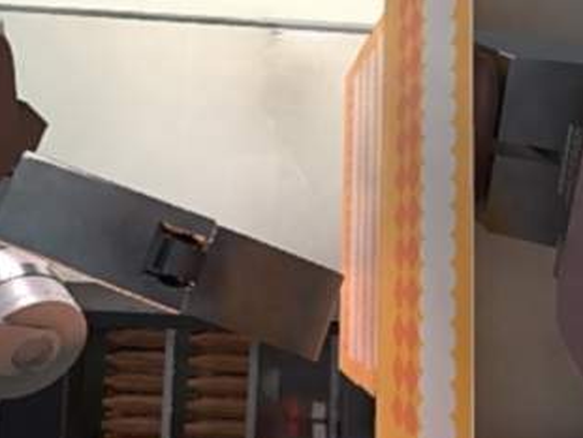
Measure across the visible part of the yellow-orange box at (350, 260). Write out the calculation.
Real size ≈ 17.0 cm
Edges: (349, 377), (352, 66)
Apparent size = √((352 - 349)² + (377 - 66)²) = 311 px
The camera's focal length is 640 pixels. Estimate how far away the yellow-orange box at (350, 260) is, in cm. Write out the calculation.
Distance from the camera = focal length × real size / apparent size = 640 × 17.0 / 311 = 35.0 cm
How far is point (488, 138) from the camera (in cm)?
11.7
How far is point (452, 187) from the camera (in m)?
0.121
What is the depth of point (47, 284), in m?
0.453
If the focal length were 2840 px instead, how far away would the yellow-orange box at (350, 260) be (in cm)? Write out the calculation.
Distance from the camera = focal length × real size / apparent size = 2840 × 17.0 / 311 = 155.2 cm
